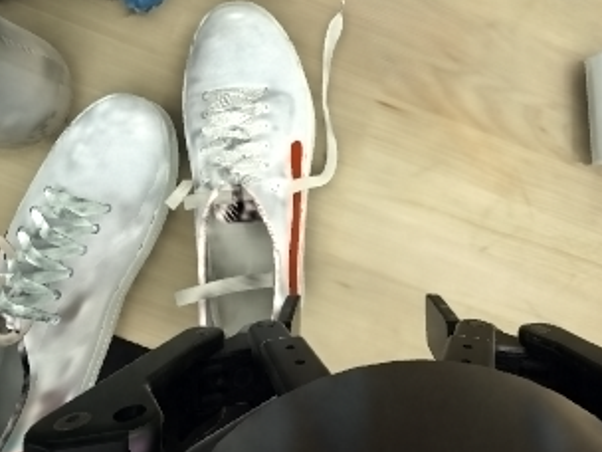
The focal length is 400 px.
<question>i need the depth for the white shoe located at (98, 217)</question>
<answer>26.1 cm.</answer>
<question>How far is the white shoe located at (98, 217) away from point (36, 209)?</question>
<answer>3.4 cm.</answer>
<question>What distance separates point (317, 375) from the camera?</question>
<answer>9.5 cm.</answer>
<question>what is distance of point (66, 254) to the camera</question>
<answer>25.1 cm.</answer>
<question>What depth does the camera see point (296, 157) at?</question>
<answer>25.6 cm.</answer>
